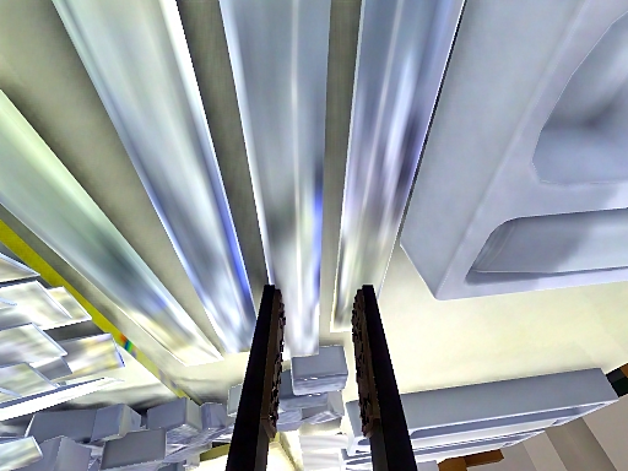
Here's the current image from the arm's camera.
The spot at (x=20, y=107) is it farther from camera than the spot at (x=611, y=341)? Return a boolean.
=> false
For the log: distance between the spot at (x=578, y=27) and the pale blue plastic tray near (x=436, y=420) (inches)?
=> 11.2 inches
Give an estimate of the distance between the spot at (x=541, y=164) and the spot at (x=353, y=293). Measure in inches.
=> 3.1 inches
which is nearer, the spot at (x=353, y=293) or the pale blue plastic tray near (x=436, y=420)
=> the spot at (x=353, y=293)
